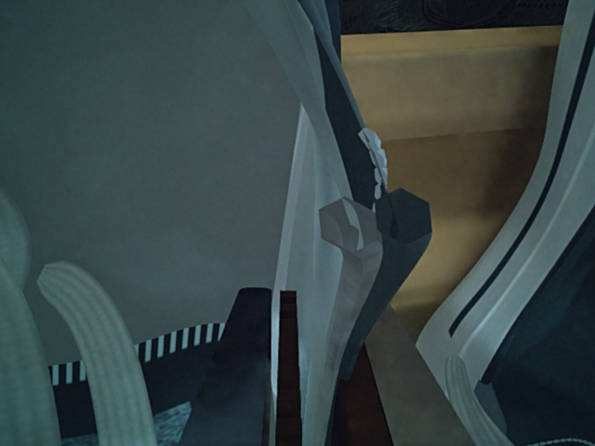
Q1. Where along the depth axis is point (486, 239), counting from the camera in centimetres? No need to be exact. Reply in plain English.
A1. Looks like 17 centimetres.

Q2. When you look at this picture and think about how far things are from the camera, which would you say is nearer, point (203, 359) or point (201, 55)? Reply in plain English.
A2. Point (201, 55) is closer to the camera.

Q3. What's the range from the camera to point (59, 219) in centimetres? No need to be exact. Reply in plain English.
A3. That's 7 centimetres.

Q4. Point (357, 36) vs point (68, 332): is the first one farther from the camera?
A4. yes

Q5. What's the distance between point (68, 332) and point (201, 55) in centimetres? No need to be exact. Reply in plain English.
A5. My estimate is 5 centimetres.

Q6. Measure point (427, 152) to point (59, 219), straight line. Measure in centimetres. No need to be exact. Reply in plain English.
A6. They're about 9 centimetres apart.

